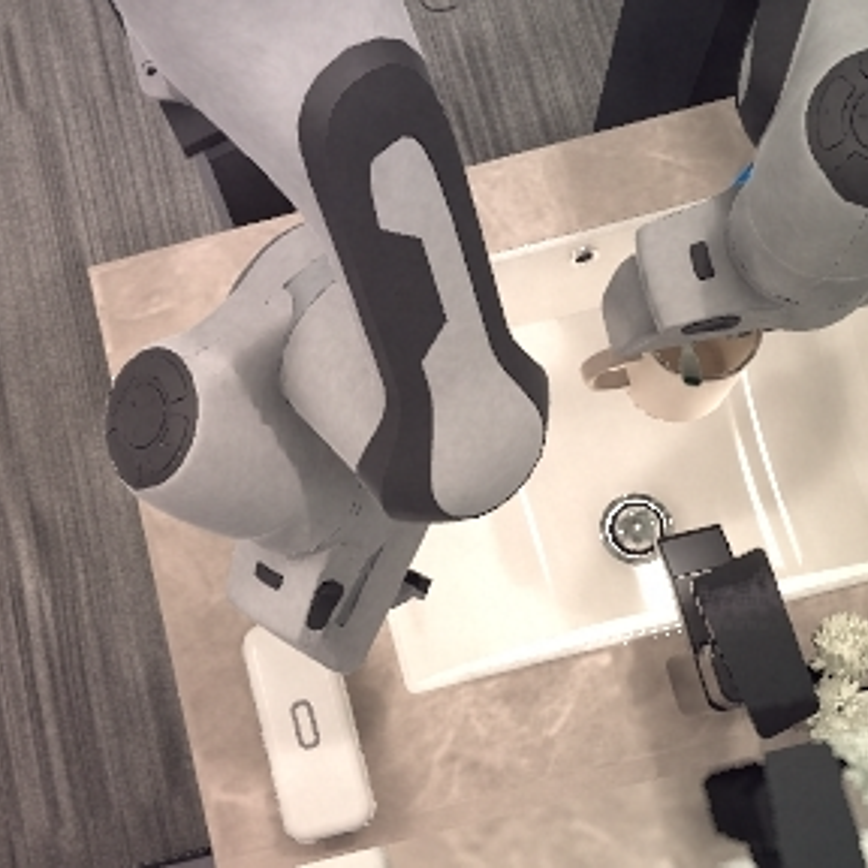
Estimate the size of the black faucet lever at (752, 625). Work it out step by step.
True span ≈ 10.4 cm
Edges: (725, 563), (795, 722)
Apparent span = √((795 − 725)² + (722 − 563)²) = 174 px
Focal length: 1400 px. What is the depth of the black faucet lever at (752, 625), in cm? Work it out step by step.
Depth = focal length × true span ÷ apparent span = 1400 × 10.4 ÷ 174 = 83.7 cm
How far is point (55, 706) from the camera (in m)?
1.858
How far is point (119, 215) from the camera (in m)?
2.010
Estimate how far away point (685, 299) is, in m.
0.764
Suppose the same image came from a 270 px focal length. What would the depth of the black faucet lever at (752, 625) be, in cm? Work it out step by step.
Depth = focal length × true span ÷ apparent span = 270 × 10.4 ÷ 174 = 16.1 cm
